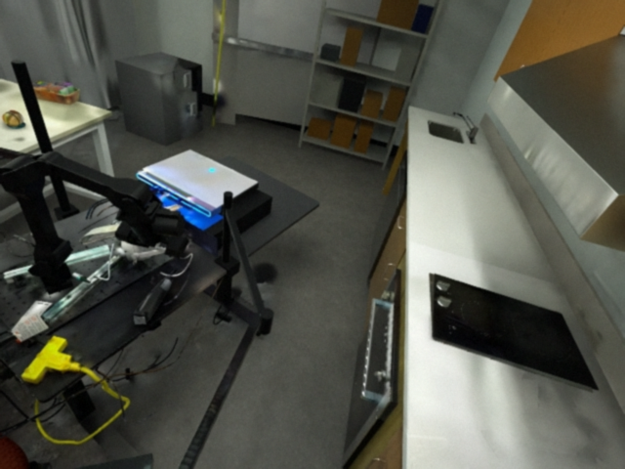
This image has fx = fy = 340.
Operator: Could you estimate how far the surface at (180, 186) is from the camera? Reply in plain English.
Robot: The surface at (180, 186) is at a depth of 131 centimeters.
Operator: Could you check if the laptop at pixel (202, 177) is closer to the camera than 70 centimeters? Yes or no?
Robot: no
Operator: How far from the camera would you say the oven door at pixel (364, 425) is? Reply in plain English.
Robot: The depth of the oven door at pixel (364, 425) is 117 centimeters.
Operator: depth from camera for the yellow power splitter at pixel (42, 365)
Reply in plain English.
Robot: Seen from the camera, the yellow power splitter at pixel (42, 365) lies at a depth of 80 centimeters.
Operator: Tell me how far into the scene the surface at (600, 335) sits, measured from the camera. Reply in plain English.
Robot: The surface at (600, 335) sits 108 centimeters from the camera.
